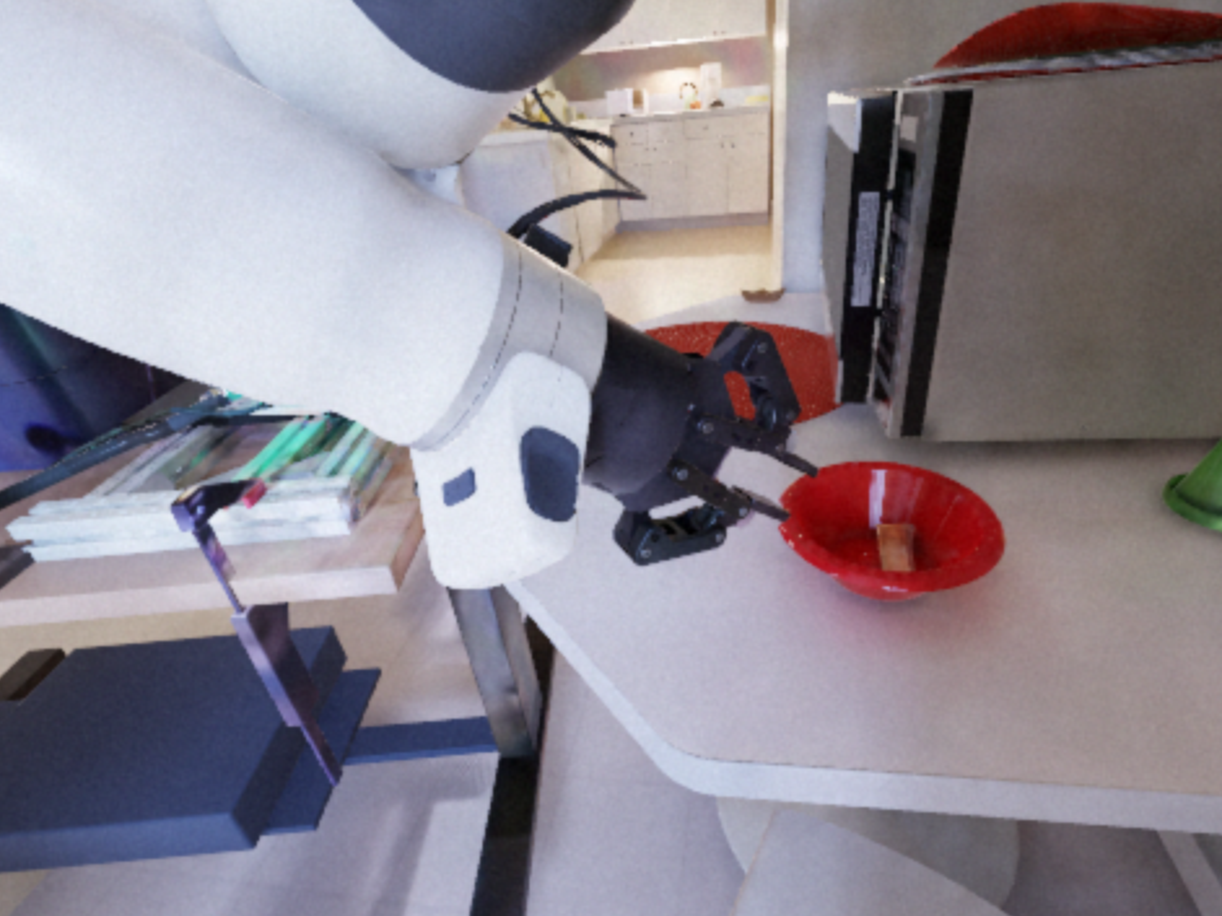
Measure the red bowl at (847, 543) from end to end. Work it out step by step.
Physical size: about 14.3 cm
Opposite edges: (781, 531), (1004, 531)
Size in the image = 1004 - 781 = 223 px
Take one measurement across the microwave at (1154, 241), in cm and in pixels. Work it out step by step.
Physical size: about 29.0 cm
Opposite edges: (1152, 67), (1158, 437)
Size in the image = sqrt((1158 - 1152)^2 + (437 - 67)^2) = 370 px
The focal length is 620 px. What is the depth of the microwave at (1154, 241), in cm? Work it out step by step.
Distance = focal length * physical size / size in the image = 620 * 29.0 / 370 = 48.6 cm
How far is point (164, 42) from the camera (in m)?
0.158
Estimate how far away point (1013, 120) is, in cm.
43.8
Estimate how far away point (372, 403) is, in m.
0.200
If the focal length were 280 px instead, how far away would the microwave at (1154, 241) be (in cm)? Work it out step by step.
Distance = focal length * physical size / size in the image = 280 * 29.0 / 370 = 21.9 cm
